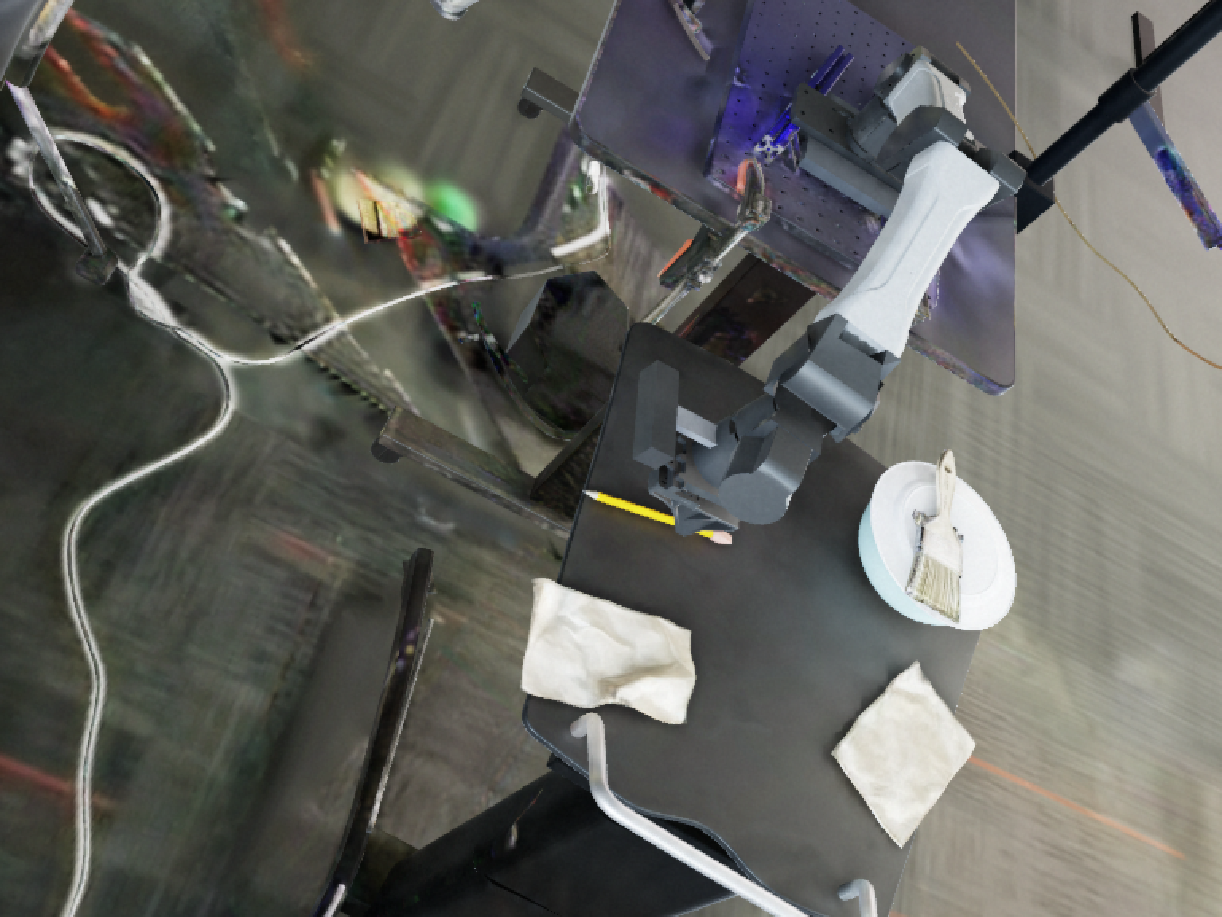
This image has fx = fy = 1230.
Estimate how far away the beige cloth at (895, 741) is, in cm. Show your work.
Actual span: about 11.0 cm
Opposite edges: (864, 711), (944, 788)
Span in the image = sqrt((944 - 864)^2 + (788 - 711)^2) = 111 px
Distance from the camera = focal length * actual span / span in the image = 1230 * 11.0 / 111 = 121.9 cm
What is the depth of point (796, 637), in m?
1.22
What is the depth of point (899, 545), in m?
1.24
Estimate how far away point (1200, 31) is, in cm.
141.6
